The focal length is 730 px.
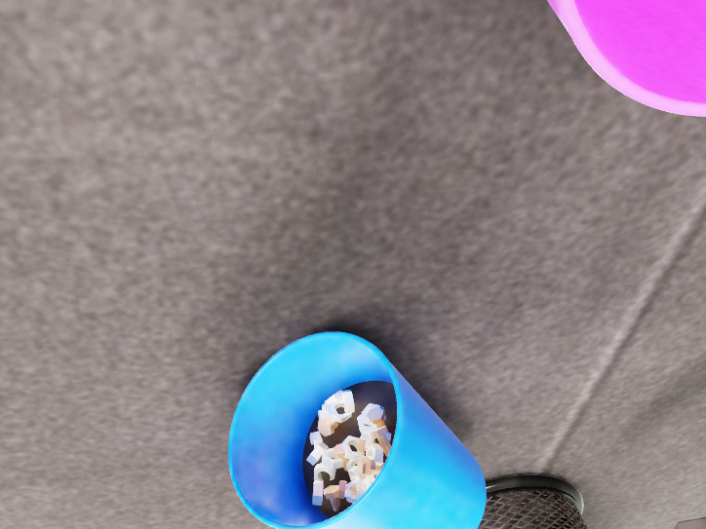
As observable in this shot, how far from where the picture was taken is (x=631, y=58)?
0.10 meters

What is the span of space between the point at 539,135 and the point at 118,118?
4.27 inches

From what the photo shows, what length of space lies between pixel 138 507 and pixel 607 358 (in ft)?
0.61

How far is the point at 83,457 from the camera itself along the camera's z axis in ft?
0.83

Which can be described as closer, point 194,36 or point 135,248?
point 194,36

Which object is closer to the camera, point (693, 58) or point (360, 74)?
point (693, 58)

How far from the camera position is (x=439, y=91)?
183mm

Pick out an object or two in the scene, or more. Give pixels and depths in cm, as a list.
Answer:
- black mesh pen holder (559,486): 32.8 cm
- blue cup (444,509): 23.1 cm

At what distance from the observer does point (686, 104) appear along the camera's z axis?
0.317 feet

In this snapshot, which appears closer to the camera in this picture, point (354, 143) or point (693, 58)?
point (693, 58)

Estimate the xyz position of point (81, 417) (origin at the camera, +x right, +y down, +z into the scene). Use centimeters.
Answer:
(-9.0, 5.1, 23.7)

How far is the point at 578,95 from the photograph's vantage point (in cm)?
19.4

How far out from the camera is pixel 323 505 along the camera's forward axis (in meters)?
0.23

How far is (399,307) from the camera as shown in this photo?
0.23 meters

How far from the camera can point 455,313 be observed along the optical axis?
241 mm

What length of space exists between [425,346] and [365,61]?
10.9 cm

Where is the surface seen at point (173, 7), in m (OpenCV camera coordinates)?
(-0.038, -0.055, 0.155)

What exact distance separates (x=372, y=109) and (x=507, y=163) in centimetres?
4.4
